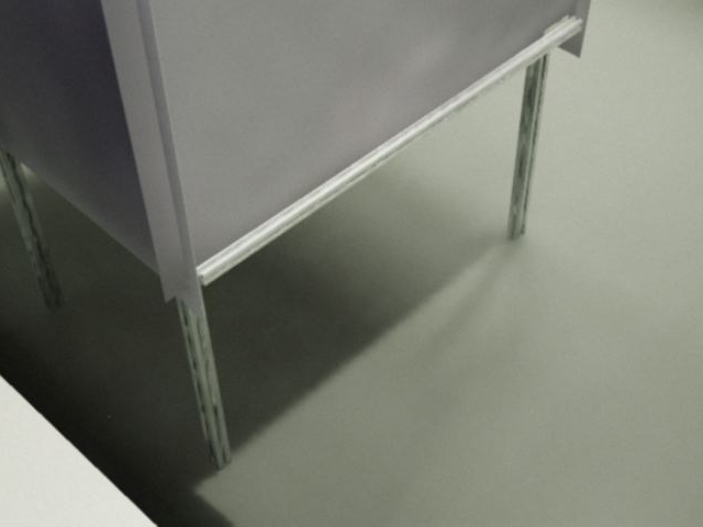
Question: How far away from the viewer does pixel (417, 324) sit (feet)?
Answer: 9.5 ft

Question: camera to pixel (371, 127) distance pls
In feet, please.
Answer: 7.3 ft

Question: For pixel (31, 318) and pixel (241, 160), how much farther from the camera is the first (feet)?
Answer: 3.2 ft

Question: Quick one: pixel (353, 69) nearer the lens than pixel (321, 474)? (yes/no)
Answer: yes

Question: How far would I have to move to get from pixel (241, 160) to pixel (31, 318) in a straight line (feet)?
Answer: 4.0 ft

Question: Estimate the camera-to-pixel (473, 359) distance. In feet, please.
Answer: 9.2 ft

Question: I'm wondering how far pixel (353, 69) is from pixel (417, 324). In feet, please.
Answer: 3.3 ft

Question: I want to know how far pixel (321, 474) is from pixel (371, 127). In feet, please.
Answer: 2.9 ft

